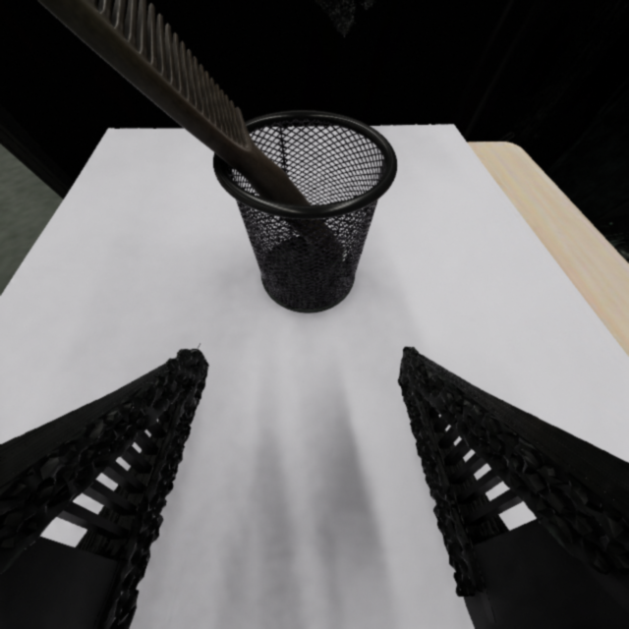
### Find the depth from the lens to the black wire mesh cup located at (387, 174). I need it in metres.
0.096 m

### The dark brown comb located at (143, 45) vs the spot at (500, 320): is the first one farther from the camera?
Nope

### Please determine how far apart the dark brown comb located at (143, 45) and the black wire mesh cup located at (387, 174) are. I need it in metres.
0.091 m

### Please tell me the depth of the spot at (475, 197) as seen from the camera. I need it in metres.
0.247 m

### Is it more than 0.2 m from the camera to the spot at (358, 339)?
Nope

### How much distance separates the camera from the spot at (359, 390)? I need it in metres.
0.147 m

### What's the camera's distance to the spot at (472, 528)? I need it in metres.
0.065 m

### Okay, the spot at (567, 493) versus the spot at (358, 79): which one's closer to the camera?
The spot at (567, 493)

